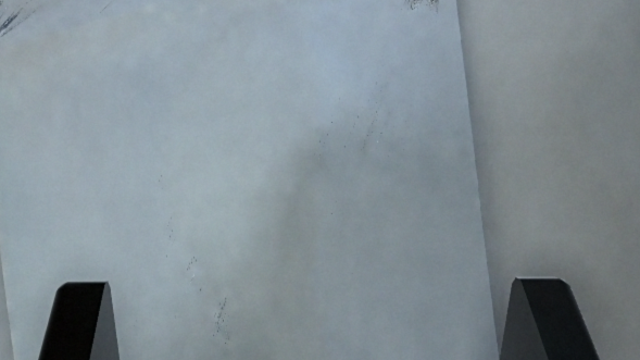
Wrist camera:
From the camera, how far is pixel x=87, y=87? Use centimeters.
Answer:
Somewhere near 15.8 cm.
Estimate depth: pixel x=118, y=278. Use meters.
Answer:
It's 0.157 m away.
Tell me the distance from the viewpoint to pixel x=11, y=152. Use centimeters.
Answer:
Looks like 15.7 cm.
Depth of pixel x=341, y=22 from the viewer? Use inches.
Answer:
Close to 6.3 in.
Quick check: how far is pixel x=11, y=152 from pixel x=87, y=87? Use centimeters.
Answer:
I'd say 1.7 cm.
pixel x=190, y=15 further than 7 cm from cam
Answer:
yep
